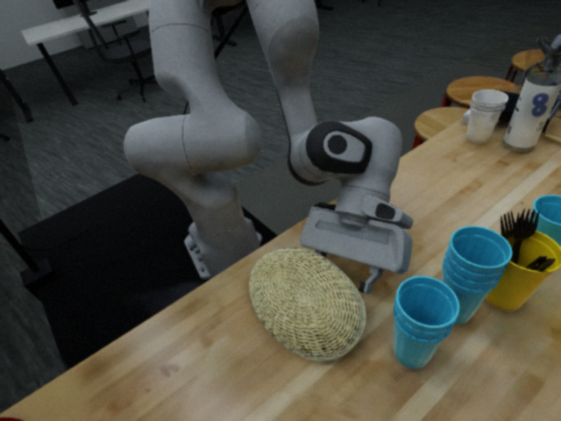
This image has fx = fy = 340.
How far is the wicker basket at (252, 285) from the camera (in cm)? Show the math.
True size ≈ 21.0 cm
Edge pixels: (262, 258), (351, 348)
Size in pixels = √((351 − 262)² + (348 − 258)²) = 127 px
Depth = focal length × true size / size in pixels = 340 × 21.0 / 127 = 56.2 cm
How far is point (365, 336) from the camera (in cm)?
57.0
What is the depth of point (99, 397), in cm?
55.1
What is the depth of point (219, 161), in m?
0.604
